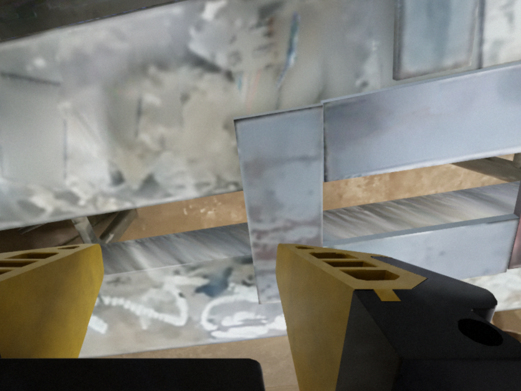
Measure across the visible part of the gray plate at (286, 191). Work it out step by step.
Real size ≈ 4.1 cm
Edges: (246, 210), (322, 199)
Size in pixels = √((322 − 246)² + (210 − 199)²) = 77 px
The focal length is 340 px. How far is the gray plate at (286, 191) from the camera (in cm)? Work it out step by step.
Distance from the camera = focal length × real size / size in pixels = 340 × 4.1 / 77 = 18.1 cm
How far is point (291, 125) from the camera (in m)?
0.165
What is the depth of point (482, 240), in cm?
19.3
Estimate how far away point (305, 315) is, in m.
0.095
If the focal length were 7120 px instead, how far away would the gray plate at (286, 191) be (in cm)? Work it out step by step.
Distance from the camera = focal length × real size / size in pixels = 7120 × 4.1 / 77 = 379.1 cm
